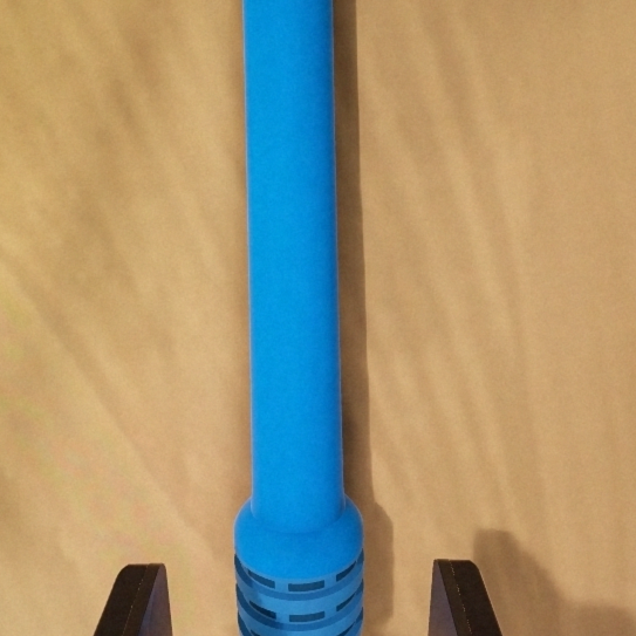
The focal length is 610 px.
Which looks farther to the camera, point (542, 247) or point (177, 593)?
point (177, 593)

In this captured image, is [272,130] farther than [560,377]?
No

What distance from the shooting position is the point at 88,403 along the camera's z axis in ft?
0.384

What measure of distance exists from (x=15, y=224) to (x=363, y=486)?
8.2cm

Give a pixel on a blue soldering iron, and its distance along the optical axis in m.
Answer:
(287,508), 0.103 m

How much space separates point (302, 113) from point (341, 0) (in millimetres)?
23

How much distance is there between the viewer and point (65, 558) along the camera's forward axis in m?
0.129

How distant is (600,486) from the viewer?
125mm

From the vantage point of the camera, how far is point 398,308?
0.365 feet

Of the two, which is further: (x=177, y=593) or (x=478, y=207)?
(x=177, y=593)

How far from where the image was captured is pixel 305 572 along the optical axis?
0.334 feet

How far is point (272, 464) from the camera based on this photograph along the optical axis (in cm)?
10.2

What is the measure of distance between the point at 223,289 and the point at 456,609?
0.063m

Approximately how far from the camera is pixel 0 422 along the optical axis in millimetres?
118

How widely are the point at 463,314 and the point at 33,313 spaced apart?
7.8 centimetres

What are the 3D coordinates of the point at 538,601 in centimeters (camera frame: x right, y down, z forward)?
(4.8, 6.1, 13.4)

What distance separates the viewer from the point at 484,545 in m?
0.129

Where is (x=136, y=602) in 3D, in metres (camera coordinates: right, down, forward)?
(-0.024, 0.038, 0.083)
